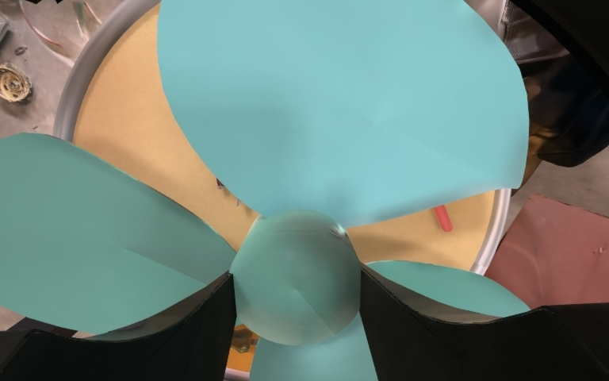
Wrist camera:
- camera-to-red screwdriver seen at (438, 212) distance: 20 cm
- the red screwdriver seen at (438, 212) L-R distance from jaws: Right 12 cm
